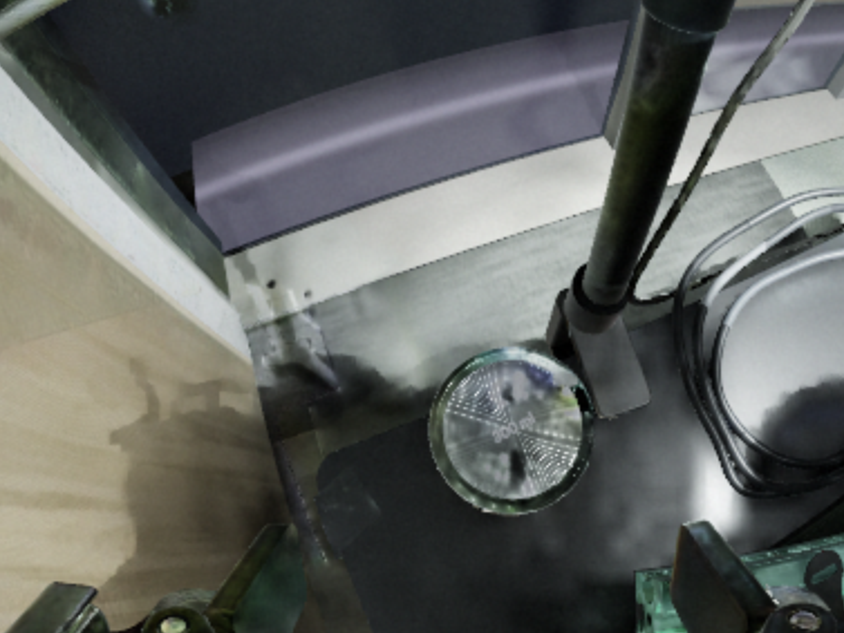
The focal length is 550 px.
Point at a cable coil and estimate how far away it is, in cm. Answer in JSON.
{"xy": [719, 423], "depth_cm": 24.7}
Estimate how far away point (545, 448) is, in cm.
19.0
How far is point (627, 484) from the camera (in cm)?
25.0
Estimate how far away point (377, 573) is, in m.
0.24
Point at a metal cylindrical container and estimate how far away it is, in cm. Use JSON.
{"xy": [511, 426], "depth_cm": 19.4}
